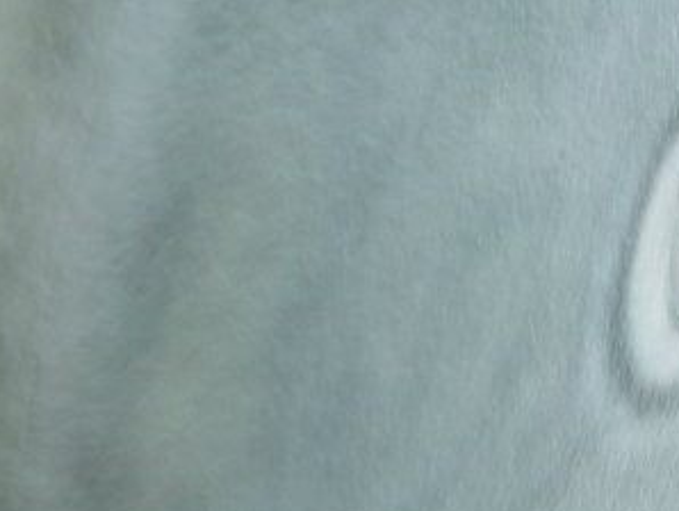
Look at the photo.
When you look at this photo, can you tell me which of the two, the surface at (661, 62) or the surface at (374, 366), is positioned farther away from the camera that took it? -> The surface at (661, 62), I'd say.
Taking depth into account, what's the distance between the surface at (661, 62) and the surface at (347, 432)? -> My estimate is 46 millimeters.
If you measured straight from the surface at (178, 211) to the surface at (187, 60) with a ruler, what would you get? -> 9 millimeters
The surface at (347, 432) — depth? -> 114 millimeters.
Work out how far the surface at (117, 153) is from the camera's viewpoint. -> The camera is 91 millimeters from the surface at (117, 153).
